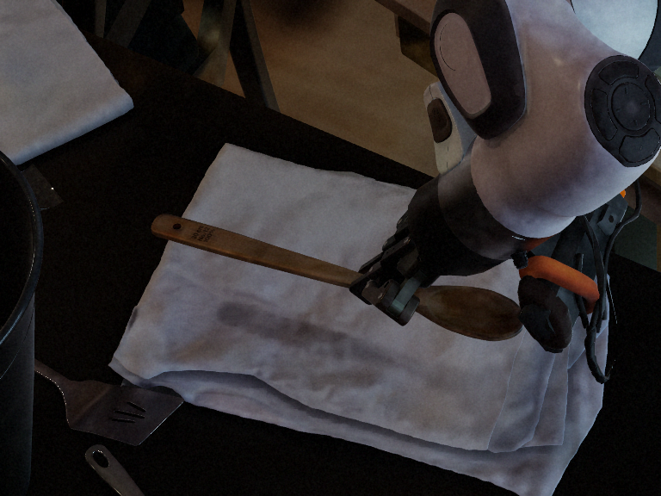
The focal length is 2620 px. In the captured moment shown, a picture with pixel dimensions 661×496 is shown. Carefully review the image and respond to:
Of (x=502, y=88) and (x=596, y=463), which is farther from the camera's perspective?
(x=596, y=463)

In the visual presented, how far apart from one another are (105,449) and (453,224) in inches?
15.17

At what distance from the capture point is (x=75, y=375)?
207.2 centimetres

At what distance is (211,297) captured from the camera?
2089 mm

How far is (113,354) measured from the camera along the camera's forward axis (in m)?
2.082

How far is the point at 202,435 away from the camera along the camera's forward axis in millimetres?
2026

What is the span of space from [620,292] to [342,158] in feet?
0.888

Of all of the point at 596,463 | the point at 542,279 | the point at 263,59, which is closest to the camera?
the point at 542,279

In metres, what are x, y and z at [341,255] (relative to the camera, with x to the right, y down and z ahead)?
(0.009, 0.006, 2.106)

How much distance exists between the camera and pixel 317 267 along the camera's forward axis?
1.979 m

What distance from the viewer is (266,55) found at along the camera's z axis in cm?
330.1

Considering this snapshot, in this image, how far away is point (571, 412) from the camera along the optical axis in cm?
200.1

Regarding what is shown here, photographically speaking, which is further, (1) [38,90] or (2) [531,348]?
(1) [38,90]

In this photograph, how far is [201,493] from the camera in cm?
199.2

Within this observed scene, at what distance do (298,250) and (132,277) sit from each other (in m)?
0.137

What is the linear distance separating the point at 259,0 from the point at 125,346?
1355mm

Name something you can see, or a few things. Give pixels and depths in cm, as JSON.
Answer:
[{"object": "metal turner", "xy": [84, 411], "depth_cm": 204.9}, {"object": "wooden spoon", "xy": [334, 274], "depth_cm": 197.3}]

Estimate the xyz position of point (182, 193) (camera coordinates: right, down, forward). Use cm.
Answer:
(-12.3, -4.5, 218.0)
